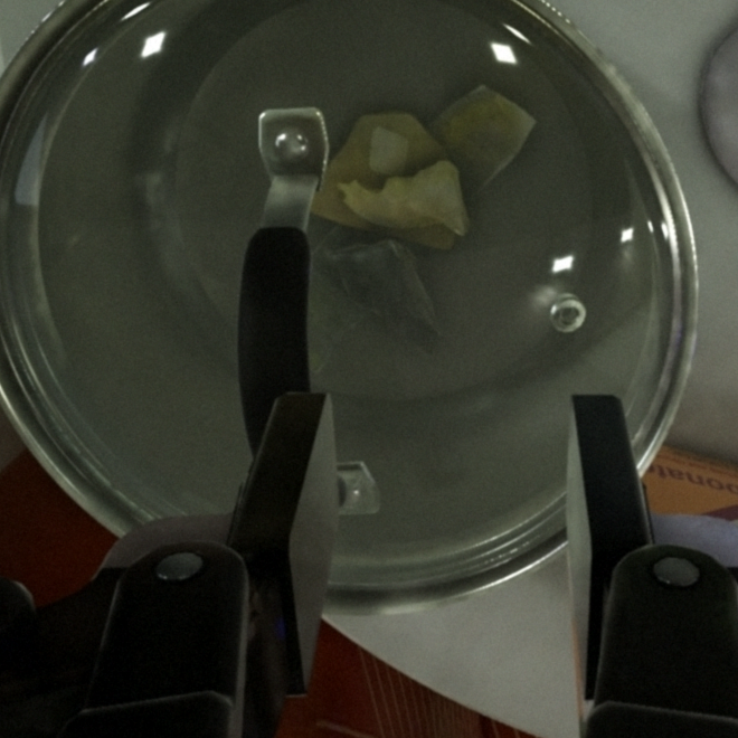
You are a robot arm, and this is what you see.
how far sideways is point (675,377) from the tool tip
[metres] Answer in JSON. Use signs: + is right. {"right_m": 0.050}
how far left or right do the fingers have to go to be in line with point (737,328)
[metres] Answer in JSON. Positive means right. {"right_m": 0.090}
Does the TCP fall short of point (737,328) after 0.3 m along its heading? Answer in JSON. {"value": false}
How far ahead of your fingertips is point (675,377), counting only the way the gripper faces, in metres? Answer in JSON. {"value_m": 0.093}
